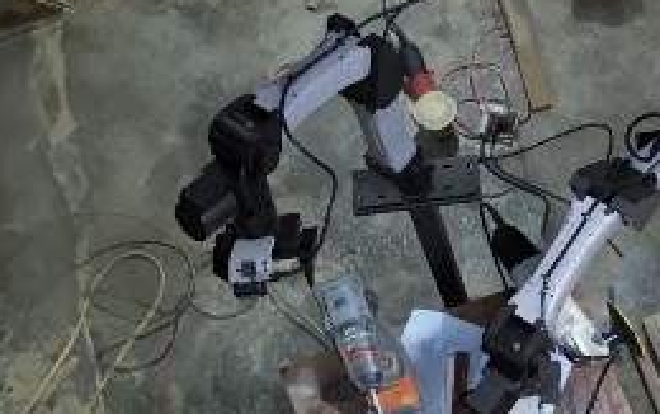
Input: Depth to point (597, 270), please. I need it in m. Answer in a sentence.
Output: That's 2.86 m.
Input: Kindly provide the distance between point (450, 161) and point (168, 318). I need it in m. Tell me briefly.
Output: 1.21 m or so.
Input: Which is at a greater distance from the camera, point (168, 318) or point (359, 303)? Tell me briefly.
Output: Looks like point (168, 318).
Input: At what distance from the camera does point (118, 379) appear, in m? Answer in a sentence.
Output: The depth is 3.03 m.
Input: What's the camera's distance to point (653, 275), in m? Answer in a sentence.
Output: That's 2.83 m.
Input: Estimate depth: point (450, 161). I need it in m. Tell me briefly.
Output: Somewhere near 2.07 m.
